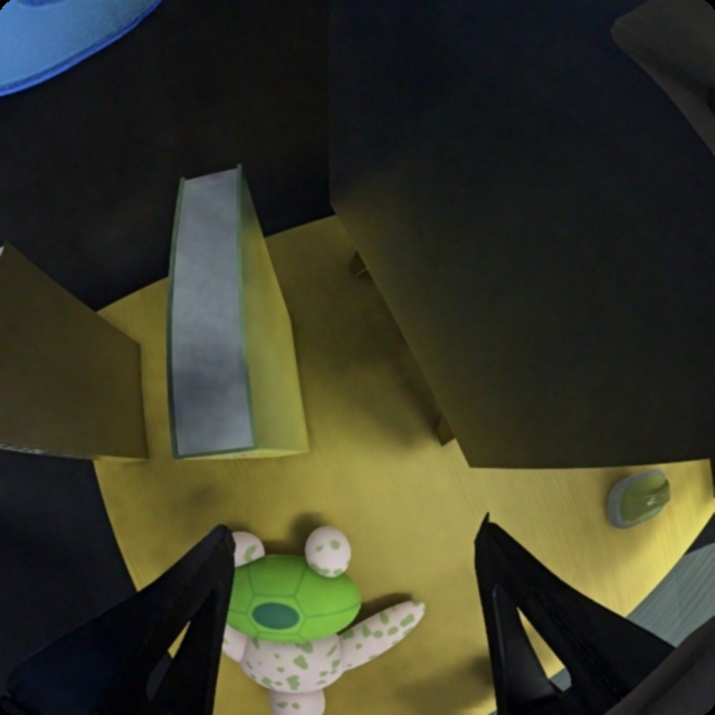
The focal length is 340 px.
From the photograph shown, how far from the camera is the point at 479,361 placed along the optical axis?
200mm

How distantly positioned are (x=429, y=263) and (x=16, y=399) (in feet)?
1.074

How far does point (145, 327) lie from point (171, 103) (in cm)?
30.3

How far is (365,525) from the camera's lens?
37.3 cm

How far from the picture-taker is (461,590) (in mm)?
351

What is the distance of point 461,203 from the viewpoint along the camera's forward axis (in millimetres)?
150

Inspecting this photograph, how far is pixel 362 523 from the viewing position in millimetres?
373

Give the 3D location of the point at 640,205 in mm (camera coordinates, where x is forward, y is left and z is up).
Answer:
(67, -80, 43)

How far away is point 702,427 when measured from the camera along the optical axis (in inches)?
2.64

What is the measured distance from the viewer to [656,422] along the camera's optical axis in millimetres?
87

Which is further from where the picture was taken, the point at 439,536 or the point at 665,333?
the point at 439,536

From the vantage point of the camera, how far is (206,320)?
0.503 feet

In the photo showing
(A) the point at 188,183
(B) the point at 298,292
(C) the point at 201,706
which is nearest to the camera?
(C) the point at 201,706

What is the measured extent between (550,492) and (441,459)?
0.169 metres

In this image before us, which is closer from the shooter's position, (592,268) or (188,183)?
(592,268)

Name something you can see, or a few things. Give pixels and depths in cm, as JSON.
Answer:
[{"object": "green book", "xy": [210, 334], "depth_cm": 15.1}, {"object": "green scrub brush", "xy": [649, 485], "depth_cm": 36.5}]

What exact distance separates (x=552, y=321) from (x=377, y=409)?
0.303 metres

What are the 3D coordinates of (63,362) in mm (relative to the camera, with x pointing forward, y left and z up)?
(243, 280, -5)
